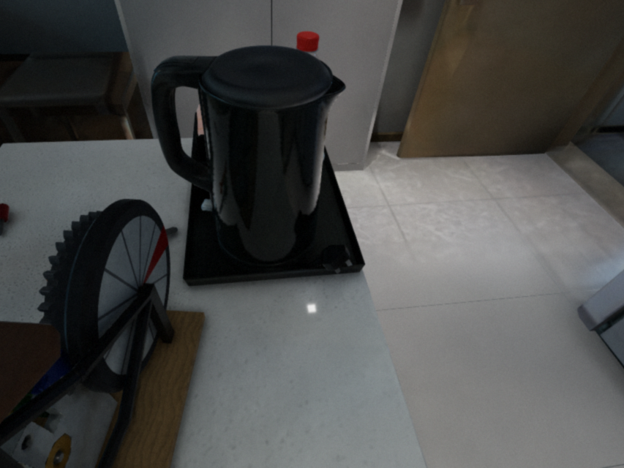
Q1. The black electric kettle at (267, 140) to pixel (440, 433), how far? Give it in millimetres.
A1. 1196

Q2. depth of the black electric kettle at (267, 140)
Give it in millimetres.
A2. 332

Q3. Could you figure out which of pixel (470, 342) and the model two-wheeler at (115, 262) is farther away?
A3. pixel (470, 342)

Q4. Please report the distance between the lens and pixel (194, 263). Give it in millimetres.
A4. 479

Q5. What's the z-distance of pixel (511, 378) from the camera? Give it in millimetres.
A5. 1313

Q6. Is pixel (451, 442) more than 2000 millimetres from where the picture was taken? True or false?
A6. false

